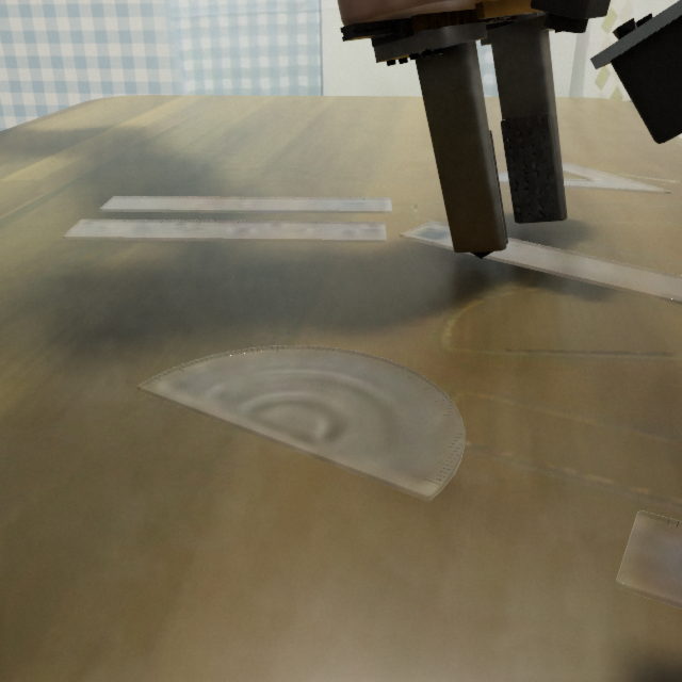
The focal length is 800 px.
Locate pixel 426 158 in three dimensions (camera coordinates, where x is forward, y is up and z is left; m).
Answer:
(0.550, 0.126, -0.059)

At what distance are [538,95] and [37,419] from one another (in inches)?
10.20

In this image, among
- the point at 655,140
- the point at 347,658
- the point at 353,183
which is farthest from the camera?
the point at 353,183

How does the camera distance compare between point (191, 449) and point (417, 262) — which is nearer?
point (191, 449)

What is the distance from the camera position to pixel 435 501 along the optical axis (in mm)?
197

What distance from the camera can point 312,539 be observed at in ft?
0.60

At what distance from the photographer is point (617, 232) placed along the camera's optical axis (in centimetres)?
39.1

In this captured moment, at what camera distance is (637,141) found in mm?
593

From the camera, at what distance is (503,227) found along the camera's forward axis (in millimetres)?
339

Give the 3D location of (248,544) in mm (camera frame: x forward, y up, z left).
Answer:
(183, -47, 21)

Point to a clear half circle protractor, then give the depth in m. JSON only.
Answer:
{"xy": [347, 413], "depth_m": 0.231}

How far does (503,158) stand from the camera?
1.794 ft

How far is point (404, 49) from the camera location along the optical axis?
31.1cm

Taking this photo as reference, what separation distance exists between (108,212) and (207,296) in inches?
5.78

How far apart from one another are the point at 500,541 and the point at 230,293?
177 mm

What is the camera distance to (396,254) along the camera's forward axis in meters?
0.37

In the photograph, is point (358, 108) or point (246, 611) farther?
point (358, 108)

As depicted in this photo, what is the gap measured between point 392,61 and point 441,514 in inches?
8.08

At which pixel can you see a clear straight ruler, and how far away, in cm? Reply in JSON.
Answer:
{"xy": [622, 275], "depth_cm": 33.0}

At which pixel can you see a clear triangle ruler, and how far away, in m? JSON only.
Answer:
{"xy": [584, 173], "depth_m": 0.492}
